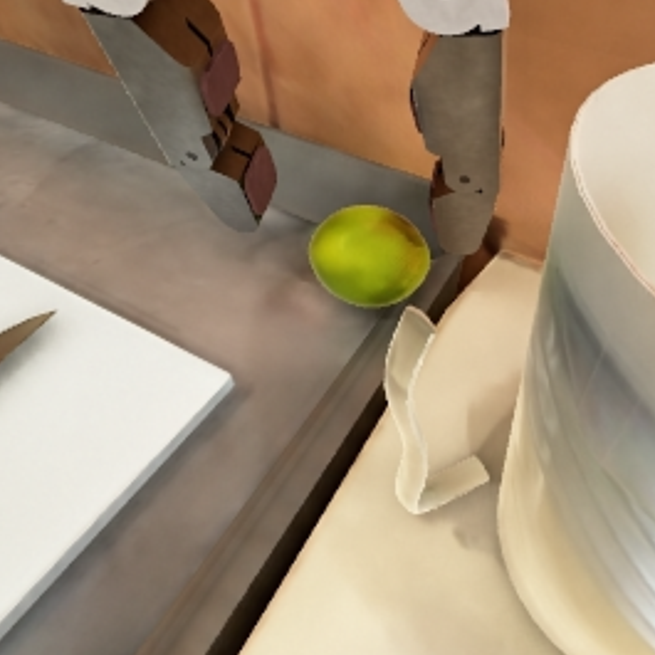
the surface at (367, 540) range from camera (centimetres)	22.0
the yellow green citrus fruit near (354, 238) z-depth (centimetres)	27.3
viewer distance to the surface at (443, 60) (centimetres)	14.3
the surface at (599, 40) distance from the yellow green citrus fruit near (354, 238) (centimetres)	15.7
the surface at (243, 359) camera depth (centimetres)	31.6
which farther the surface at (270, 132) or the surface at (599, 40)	surface at (270, 132)
